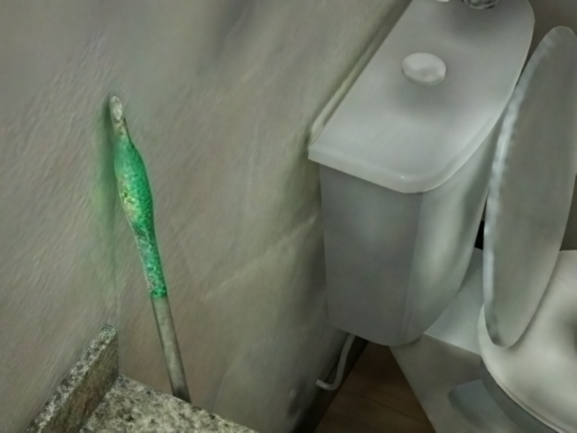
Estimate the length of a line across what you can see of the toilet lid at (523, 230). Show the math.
Real size: about 45.6 cm
Edges: (504, 348), (558, 26)
Size in the image = sqrt((558 - 504)^2 + (348 - 26)^2) = 326 px
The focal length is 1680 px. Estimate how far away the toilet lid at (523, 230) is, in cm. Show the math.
Depth = focal length * real size / size in the image = 1680 * 45.6 / 326 = 235.0 cm
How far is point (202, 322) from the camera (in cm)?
207.8
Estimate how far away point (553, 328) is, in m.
2.471
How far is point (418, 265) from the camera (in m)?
2.320
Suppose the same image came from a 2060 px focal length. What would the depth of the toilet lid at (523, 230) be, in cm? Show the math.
Depth = focal length * real size / size in the image = 2060 * 45.6 / 326 = 288.1 cm
